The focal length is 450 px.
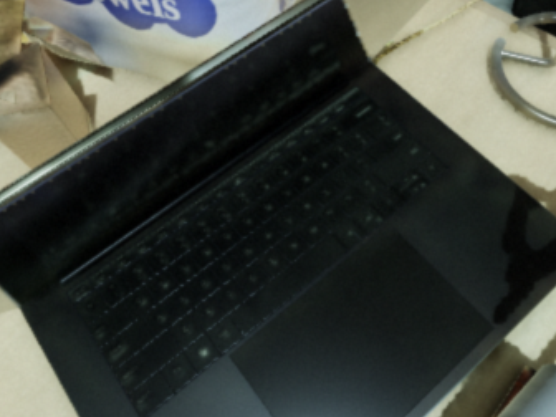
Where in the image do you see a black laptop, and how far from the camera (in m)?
(301, 201), 0.341 m

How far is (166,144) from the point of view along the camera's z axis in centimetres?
17.6

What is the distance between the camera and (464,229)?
329 mm

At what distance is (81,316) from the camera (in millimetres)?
311

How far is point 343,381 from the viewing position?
29.0 cm

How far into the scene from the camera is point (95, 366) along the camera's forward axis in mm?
298

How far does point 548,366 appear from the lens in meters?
0.250

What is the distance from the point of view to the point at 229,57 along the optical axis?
0.138 meters

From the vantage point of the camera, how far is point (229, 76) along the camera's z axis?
0.150 m

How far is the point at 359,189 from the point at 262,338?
5.23 inches

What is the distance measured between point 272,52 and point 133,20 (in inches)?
9.48

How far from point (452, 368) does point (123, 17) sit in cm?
35.3

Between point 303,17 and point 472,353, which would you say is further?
point 472,353

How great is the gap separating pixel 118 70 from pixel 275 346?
30.1cm

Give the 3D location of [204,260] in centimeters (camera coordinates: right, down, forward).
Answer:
(-5.4, 3.7, 32.5)

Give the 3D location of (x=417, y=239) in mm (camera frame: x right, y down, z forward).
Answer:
(101, 21, 327)
